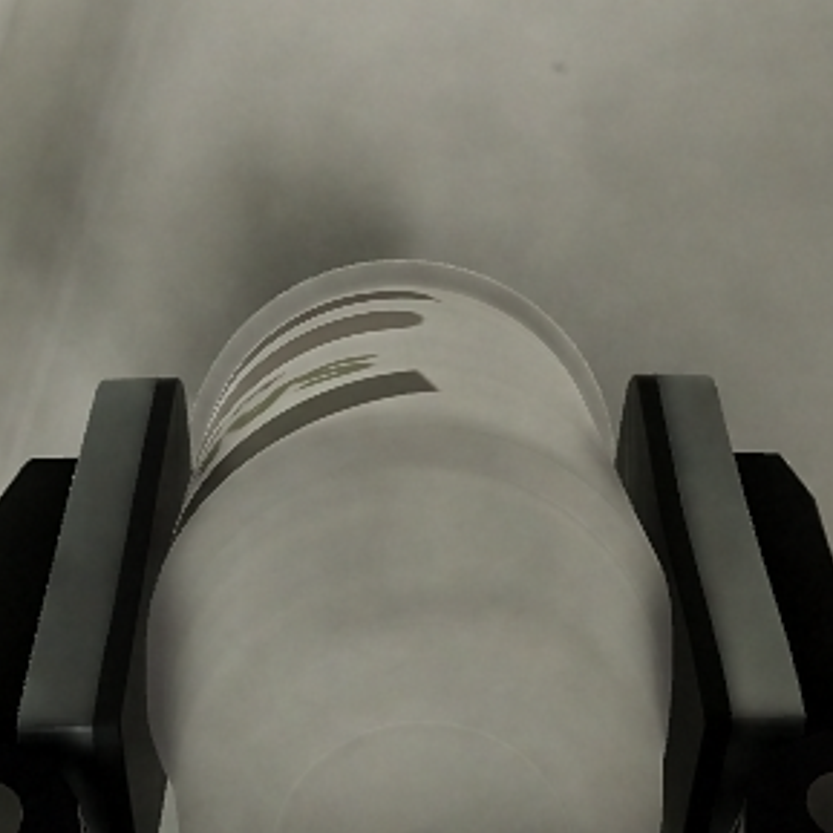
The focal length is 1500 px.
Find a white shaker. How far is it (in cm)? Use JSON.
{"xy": [315, 730], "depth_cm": 8.6}
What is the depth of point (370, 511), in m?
0.10
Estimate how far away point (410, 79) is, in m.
0.18
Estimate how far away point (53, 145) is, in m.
0.18
